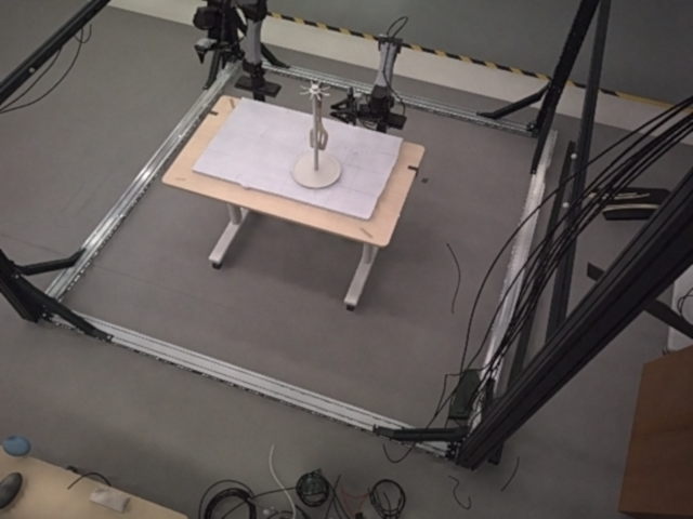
The white utensil stand at x=310, y=165 is at a depth of 8.2 ft.
The spot at x=646, y=322 has a depth from the camera of 9.4 ft.
The estimated distance from the spot at x=133, y=264 to the spot at x=61, y=508 is 4.8 ft.
The depth of the spot at x=205, y=500 is 7.6 ft.
The distance between the lens and the spot at x=61, y=508 is 5.6 ft.
The spot at x=288, y=107 appears at a camera distance of 12.1 ft.
Measured from the camera, the spot at x=52, y=330 is 8.9 ft away.
